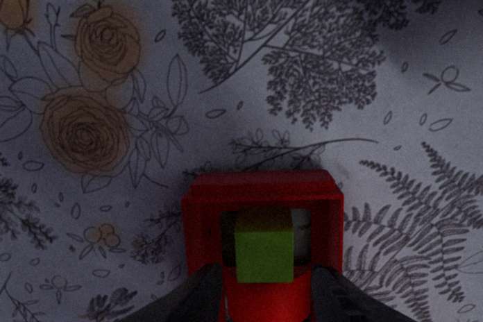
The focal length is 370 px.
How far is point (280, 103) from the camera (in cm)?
16.2
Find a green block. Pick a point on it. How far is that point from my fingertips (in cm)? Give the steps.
Where the fingertips would meet: at (266, 261), depth ≈ 14.1 cm
Green block: at (266, 258), depth ≈ 16.0 cm
Forward = object depth - fingertip depth = 16.0 - 14.1 = 1.9 cm
Right of the fingertips ≈ 0.0 cm
Down from the fingertips ≈ 0.2 cm
Total distance = √(forward² + right² + down²) = √(1.9² + 0.0² + 0.2²) = 1.9 cm
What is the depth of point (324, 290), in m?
0.119
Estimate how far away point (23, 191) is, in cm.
18.0
